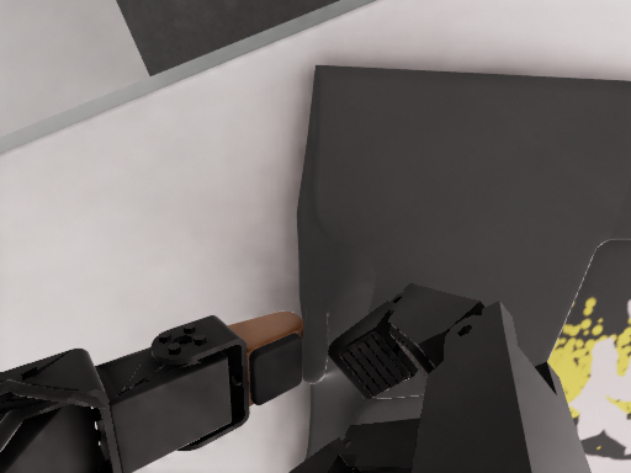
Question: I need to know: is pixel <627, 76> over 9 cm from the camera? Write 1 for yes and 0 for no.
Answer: 1

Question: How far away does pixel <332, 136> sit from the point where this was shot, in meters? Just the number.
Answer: 0.142

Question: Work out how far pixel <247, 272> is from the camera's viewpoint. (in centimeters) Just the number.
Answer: 18.6

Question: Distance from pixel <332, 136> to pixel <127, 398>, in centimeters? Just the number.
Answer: 10.4

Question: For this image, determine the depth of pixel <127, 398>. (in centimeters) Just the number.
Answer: 11.1

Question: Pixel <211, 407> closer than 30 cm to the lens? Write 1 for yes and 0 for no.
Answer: 1

